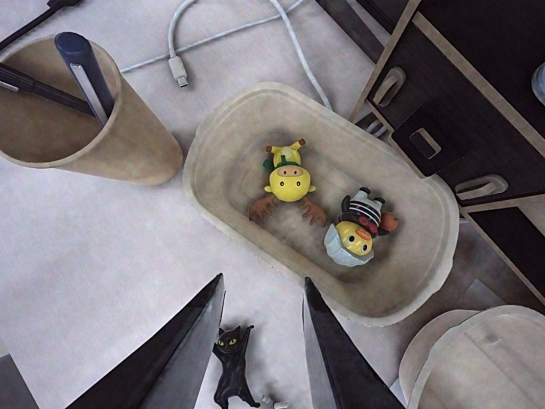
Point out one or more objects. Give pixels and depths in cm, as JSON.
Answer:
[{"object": "black cable", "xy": [32, 25], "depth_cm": 24.0}, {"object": "dark blue pen", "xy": [67, 43], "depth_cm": 8.6}, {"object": "white charging cable", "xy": [176, 64], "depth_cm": 21.6}, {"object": "yellow toy moose", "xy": [285, 165], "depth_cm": 17.9}]

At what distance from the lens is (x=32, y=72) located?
0.448ft

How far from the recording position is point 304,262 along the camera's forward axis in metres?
0.169

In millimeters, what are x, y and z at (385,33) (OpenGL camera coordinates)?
(113, 170, -215)

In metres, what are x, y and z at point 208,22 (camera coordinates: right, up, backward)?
(-0.065, 0.187, -0.231)

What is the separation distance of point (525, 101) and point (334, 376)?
12.9cm

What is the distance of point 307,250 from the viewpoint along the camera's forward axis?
188 mm

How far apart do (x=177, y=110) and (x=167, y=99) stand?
0.052 feet

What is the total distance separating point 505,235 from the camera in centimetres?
14.0

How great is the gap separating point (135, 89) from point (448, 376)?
1.220 feet

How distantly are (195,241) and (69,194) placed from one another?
12.8 cm

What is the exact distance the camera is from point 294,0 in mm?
227

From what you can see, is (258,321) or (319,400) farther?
(258,321)

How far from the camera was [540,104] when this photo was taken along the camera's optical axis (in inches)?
3.40

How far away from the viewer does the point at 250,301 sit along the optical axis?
7.38 inches

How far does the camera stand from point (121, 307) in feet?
0.640

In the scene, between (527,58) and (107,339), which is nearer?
(527,58)

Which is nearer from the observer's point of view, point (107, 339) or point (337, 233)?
point (337, 233)
